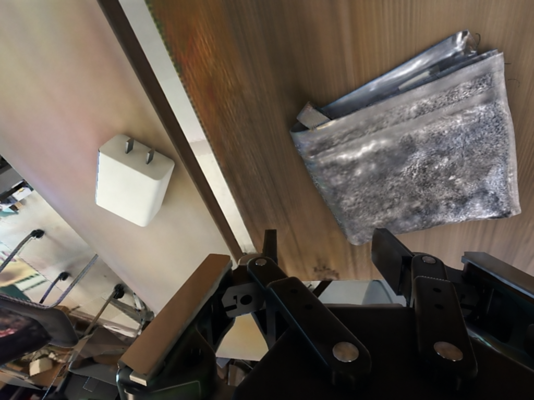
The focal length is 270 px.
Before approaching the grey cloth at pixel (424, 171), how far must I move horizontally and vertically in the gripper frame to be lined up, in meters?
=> 0.117 meters right, then 0.025 meters up
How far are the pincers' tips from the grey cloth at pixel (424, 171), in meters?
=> 0.158 meters
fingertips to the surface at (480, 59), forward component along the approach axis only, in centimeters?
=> 8.1 centimeters
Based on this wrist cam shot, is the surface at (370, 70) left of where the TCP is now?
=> No
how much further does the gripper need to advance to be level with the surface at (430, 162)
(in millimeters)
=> 101 millimeters
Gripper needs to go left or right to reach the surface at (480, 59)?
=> Right
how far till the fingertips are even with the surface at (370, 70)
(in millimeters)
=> 106 millimeters
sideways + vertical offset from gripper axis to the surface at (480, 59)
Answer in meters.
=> 0.132 meters right, then 0.119 meters up
